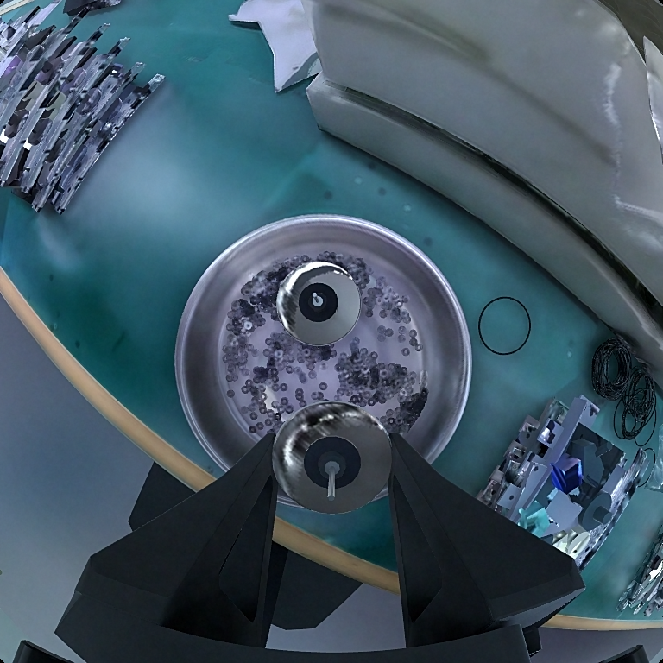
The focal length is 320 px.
**How far does the flywheel @ (313,474) lie from the point of view of this shot, in centimetres?**
9.4 cm.

**Is the distance from the camera to the metal dish @ (377,246) smaller than the distance from the camera to pixel (312,426)? Reply YES or NO.**
NO.

**please estimate depth for pixel (427,295)
Answer in centimetres.**
14.1 cm.

**What depth would a depth sensor at the camera report for pixel (454,528), in centimetres?**
4.9 cm.

**Pick the nearer of pixel (432,508) and pixel (465,118).**
Pixel (432,508).

**For this image, determine the depth of pixel (224,303). Answer in centimetres.**
14.7 cm.

**How much distance separates the camera from pixel (91,566), in centimetres?**
3.2 cm.

**Between the metal dish @ (377,246) and the flywheel @ (313,474), how far is it, in centimetres?**
9.8 cm.

